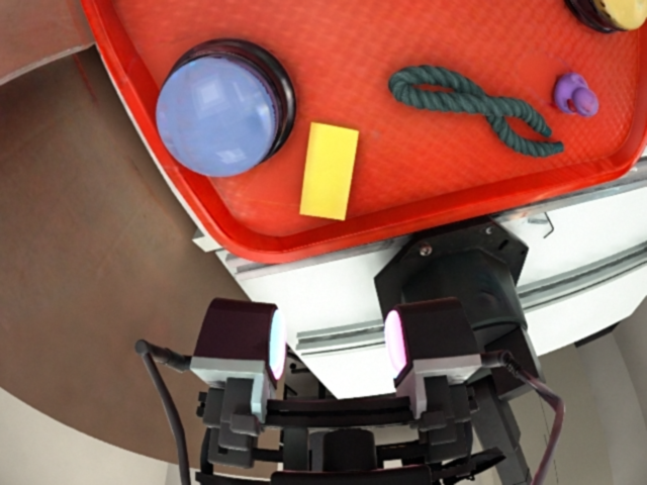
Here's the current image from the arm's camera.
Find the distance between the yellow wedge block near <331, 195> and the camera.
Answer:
It's roughly 187 millimetres from the lens.
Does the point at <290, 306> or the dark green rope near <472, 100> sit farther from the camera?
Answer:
I think the point at <290, 306>.
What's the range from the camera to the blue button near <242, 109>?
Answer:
129 millimetres or so.
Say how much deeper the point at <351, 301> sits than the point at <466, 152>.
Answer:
It's 158 millimetres deeper.
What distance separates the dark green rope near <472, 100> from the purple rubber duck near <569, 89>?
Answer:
About 83 millimetres apart.
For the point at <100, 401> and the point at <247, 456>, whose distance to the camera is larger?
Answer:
The point at <100, 401> is the more distant one.
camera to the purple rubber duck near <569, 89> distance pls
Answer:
The camera is 121 millimetres from the purple rubber duck near <569, 89>.
